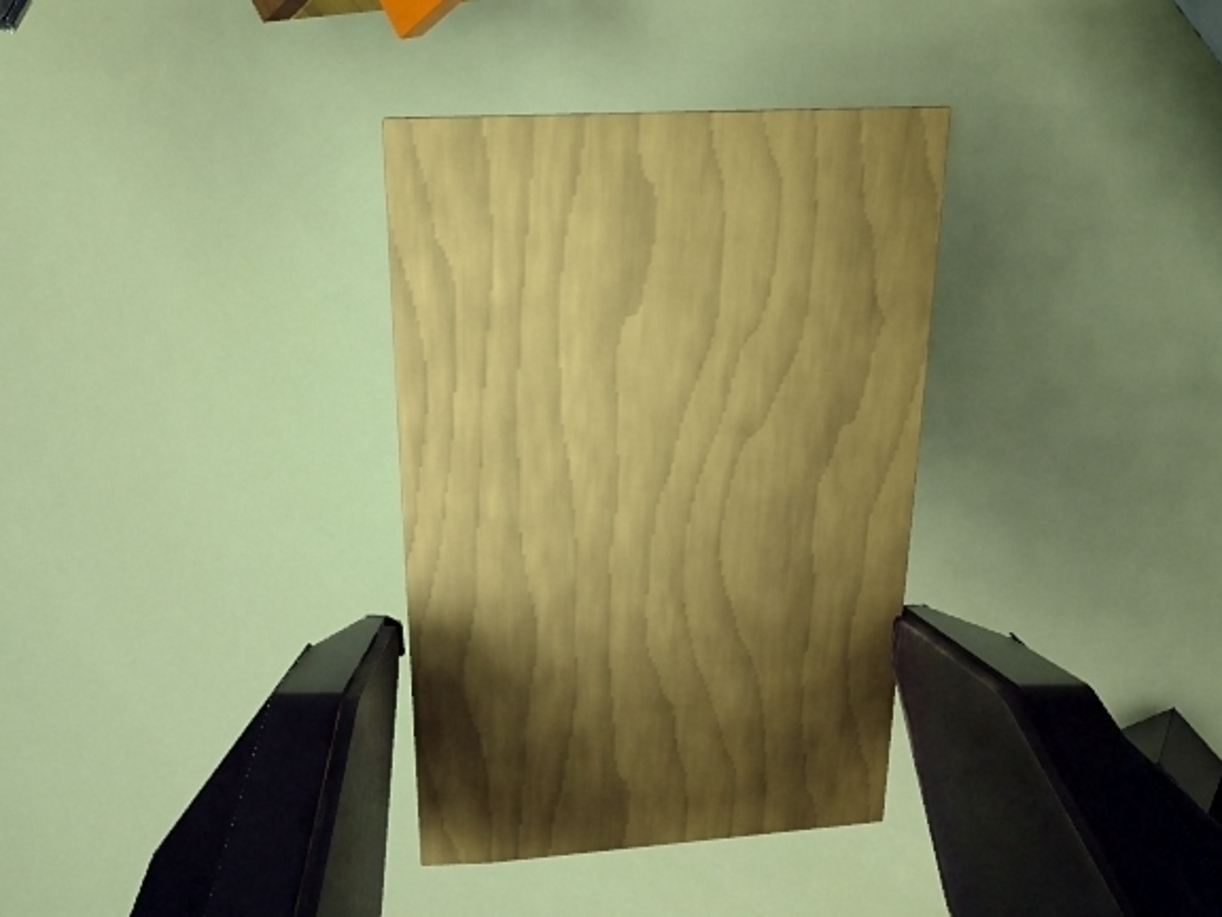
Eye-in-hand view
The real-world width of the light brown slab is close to 0.054 m.
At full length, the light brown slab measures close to 0.079 m.
